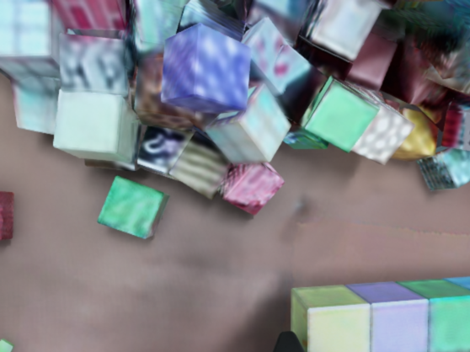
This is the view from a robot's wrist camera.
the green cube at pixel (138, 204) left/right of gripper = left
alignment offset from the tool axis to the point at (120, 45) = 5.9 cm left / 9.4 cm up
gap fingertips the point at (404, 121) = 9.3 cm
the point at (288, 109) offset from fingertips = 0.1 cm right / 7.2 cm up / 4.2 cm forward
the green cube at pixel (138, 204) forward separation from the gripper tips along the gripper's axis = 3.7 cm
